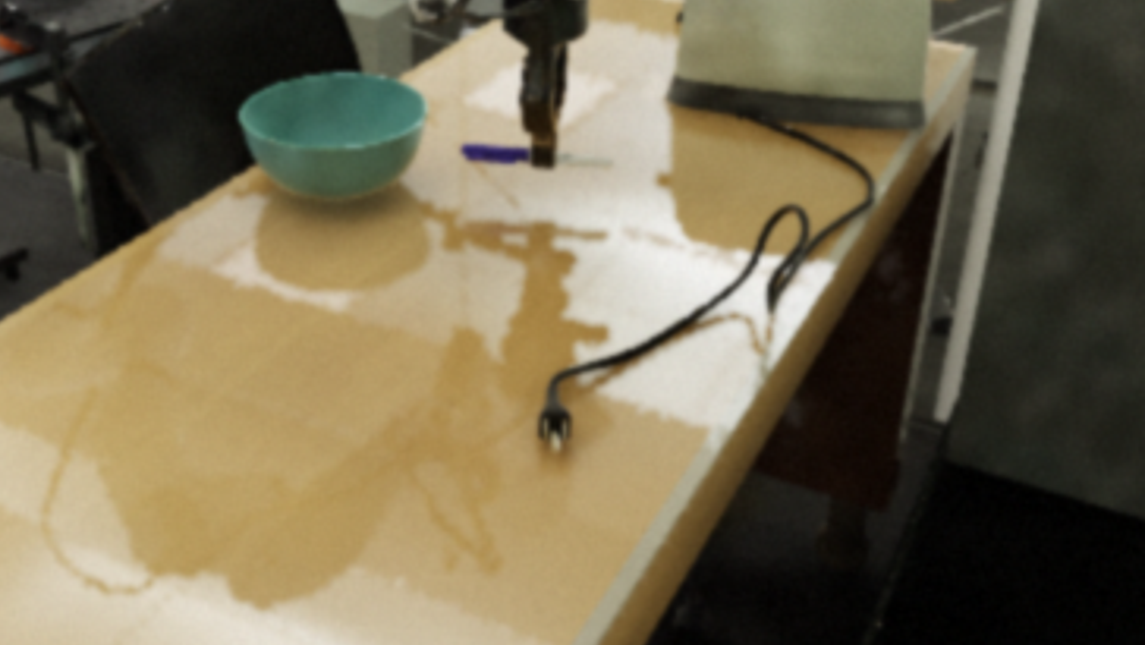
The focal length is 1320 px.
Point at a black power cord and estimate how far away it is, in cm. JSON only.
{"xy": [552, 413], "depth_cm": 88.5}
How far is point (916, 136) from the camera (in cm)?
134.6
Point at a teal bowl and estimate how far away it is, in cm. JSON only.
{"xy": [290, 136], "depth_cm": 127.2}
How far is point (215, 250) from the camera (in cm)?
112.4
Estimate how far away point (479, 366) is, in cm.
97.7
